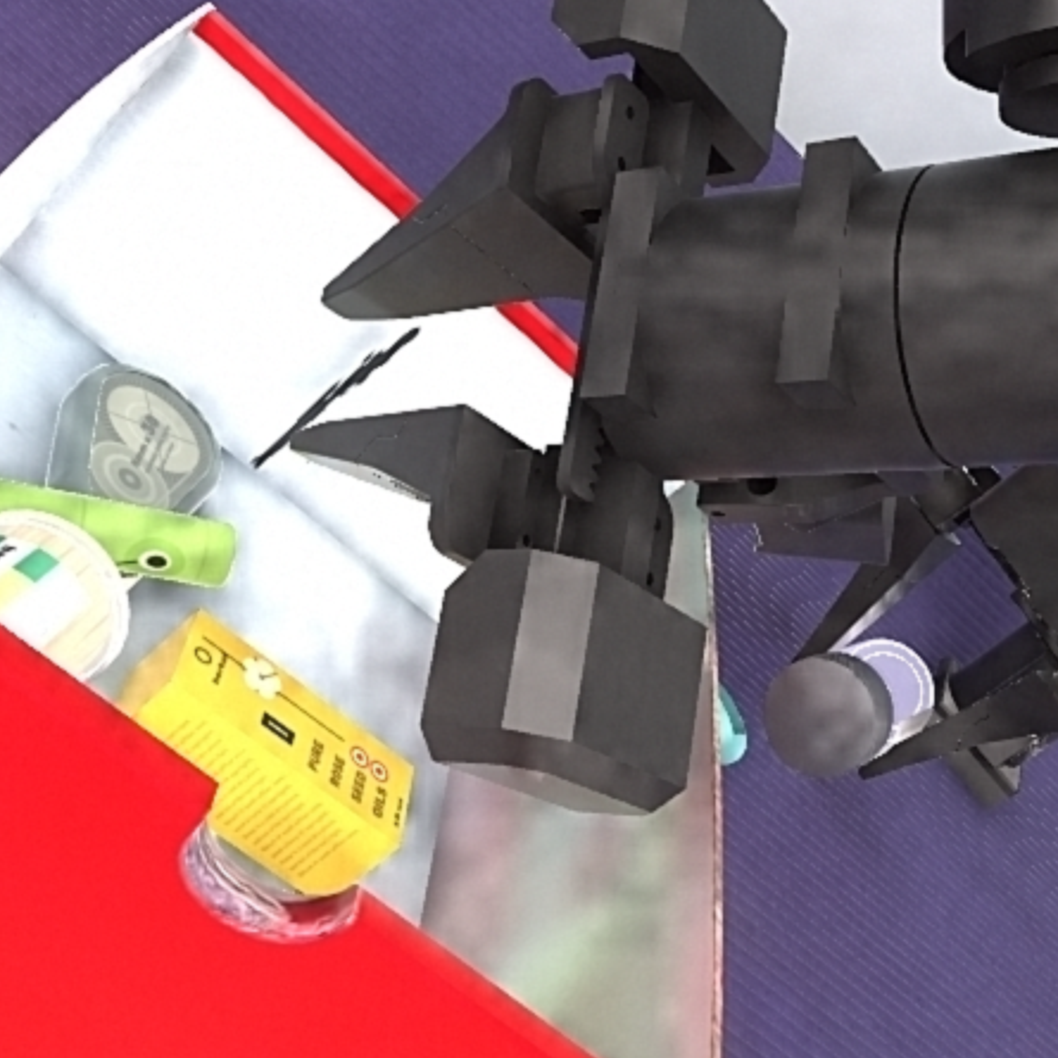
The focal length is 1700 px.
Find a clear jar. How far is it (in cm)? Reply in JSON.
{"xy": [842, 697], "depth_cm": 52.9}
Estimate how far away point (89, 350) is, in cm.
51.2
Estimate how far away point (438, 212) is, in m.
0.36
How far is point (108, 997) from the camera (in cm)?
28.8
